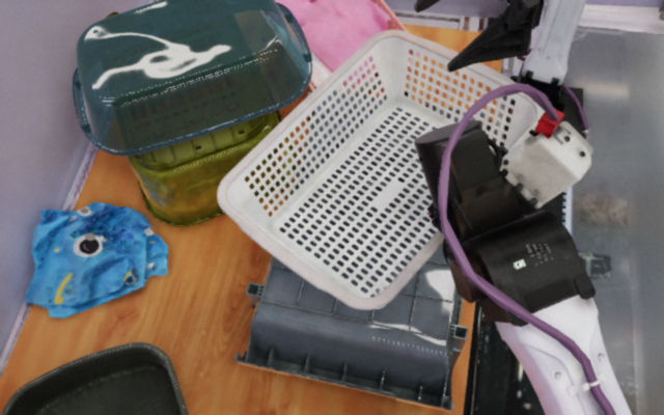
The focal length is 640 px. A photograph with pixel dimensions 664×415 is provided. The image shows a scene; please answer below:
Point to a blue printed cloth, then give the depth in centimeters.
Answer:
[61,282], 103.9 centimeters

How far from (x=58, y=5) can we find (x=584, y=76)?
0.933 meters

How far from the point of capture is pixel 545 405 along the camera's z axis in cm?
47.4

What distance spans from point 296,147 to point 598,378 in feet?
1.619

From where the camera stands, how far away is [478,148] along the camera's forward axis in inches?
19.53

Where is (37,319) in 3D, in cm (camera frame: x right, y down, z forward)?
(-47.5, 18.0, 103.5)

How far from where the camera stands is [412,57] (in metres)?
0.865

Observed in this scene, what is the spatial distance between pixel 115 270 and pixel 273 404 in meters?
0.338

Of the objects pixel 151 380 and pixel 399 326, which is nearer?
pixel 399 326

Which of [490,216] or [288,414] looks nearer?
[490,216]

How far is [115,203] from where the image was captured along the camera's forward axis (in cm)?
112.3

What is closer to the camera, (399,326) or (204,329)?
(399,326)

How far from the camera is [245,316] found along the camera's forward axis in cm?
101.5

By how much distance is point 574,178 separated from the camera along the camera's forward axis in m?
0.584

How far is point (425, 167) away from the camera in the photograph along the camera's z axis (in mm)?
528

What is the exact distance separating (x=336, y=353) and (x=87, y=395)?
404mm

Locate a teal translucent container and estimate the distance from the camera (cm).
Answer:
[220, 81], 92.2 cm

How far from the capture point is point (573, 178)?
1.917ft

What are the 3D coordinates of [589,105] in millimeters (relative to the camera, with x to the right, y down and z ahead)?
(464, -184, 1155)
